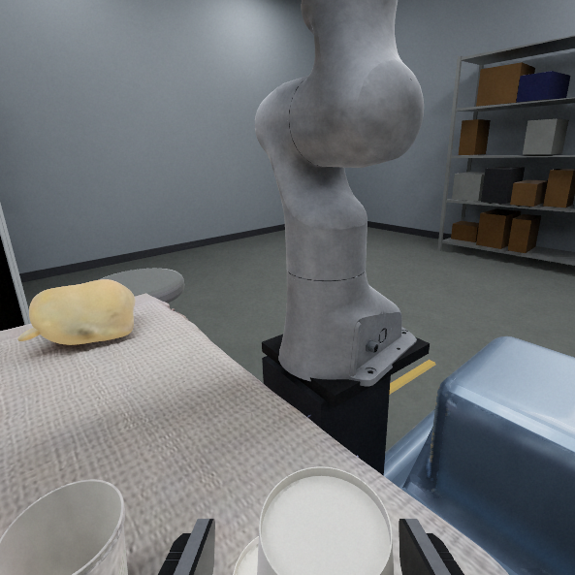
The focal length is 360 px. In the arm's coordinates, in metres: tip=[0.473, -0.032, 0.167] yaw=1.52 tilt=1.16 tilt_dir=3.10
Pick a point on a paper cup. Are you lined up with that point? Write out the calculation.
Paper cup: pixel (77, 511)
Where the gripper would land if lowered vertically: below the image
Offset right in the image ≈ -0.161 m
Offset up in the image ≈ 0.082 m
Image right, in the arm's axes = (cos(yaw), sin(yaw)) = (cos(1.52), sin(1.52)) = (0.051, 0.999)
Image up, in the arm's axes = (-sin(yaw), cos(yaw)) = (-0.999, 0.051)
Move = offset right × image right + offset up × image up = -0.161 × (0.051, 0.999) + 0.082 × (-0.999, 0.051) = (-0.090, -0.157) m
New position = tip + move = (0.473, -0.032) + (-0.090, -0.157) = (0.383, -0.189) m
Length of the move = √((-0.090)² + (-0.157)²) = 0.181 m
Lined up (within 0.02 m)? 0.181 ≥ 0.02, so no
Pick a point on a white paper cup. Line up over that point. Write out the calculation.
White paper cup: pixel (117, 555)
Where the gripper would land if lowered vertically: below the image
Offset right in the image ≈ -0.118 m
Offset up in the image ≈ 0.050 m
Image right, in the arm's axes = (cos(yaw), sin(yaw)) = (cos(1.52), sin(1.52)) = (0.051, 0.999)
Image up, in the arm's axes = (-sin(yaw), cos(yaw)) = (-0.999, 0.051)
Move = offset right × image right + offset up × image up = -0.118 × (0.051, 0.999) + 0.050 × (-0.999, 0.051) = (-0.056, -0.115) m
New position = tip + move = (0.473, -0.032) + (-0.056, -0.115) = (0.417, -0.147) m
Length of the move = √((-0.056)² + (-0.115)²) = 0.128 m
Lined up already (within 0.02 m)? 0.128 ≥ 0.02, so no
